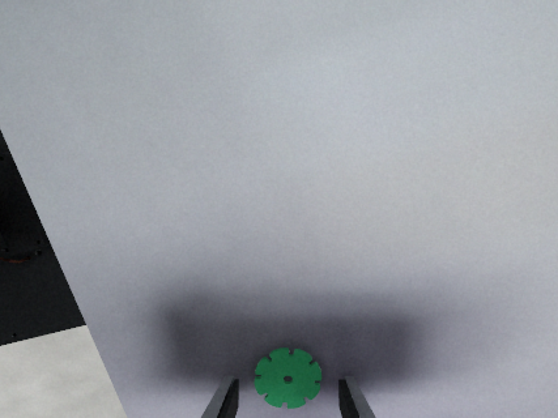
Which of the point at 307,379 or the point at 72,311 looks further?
the point at 72,311

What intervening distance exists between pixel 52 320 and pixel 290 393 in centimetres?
61.3

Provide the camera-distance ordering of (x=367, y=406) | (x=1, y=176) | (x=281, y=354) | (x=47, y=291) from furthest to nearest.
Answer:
(x=47, y=291) → (x=1, y=176) → (x=281, y=354) → (x=367, y=406)

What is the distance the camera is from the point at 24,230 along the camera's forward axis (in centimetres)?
50.7

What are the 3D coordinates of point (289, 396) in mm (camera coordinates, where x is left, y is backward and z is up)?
(-6, -140, -94)

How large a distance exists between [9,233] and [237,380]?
1.924ft

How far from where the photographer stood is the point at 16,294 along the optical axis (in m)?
0.548

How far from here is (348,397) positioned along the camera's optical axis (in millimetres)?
113

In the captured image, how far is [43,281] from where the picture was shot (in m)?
0.540

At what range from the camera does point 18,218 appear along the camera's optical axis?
1.651 ft

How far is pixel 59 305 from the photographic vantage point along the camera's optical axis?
548mm

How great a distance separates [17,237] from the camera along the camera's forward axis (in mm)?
510

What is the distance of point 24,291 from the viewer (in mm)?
546

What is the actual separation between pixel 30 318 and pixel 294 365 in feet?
2.128

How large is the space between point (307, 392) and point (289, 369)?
1.6 cm

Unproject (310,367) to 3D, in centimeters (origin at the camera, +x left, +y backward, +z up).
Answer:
(-1.6, -13.6, -7.8)

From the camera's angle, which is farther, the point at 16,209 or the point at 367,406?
the point at 16,209

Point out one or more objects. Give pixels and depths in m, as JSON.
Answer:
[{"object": "green snowflake block", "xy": [307, 372], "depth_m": 0.137}]
